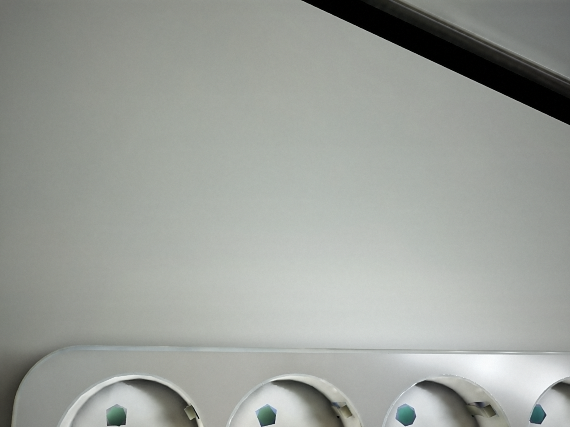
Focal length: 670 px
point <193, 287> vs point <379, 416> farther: Point <193, 287>
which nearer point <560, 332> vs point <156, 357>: Point <156, 357>
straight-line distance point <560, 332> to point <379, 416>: 100 mm
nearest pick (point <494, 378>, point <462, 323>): Point <494, 378>
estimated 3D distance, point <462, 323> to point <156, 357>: 115 mm
